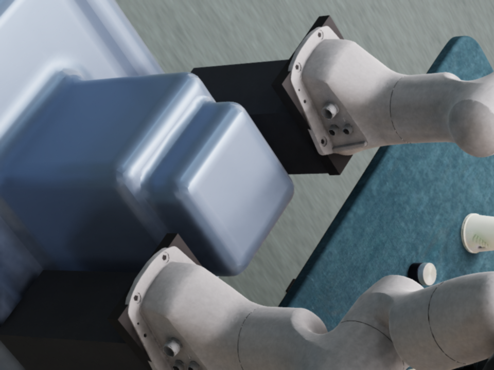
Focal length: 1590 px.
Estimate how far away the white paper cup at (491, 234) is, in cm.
294.6
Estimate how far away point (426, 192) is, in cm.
286.2
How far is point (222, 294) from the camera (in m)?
2.297
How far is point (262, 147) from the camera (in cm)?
248.6
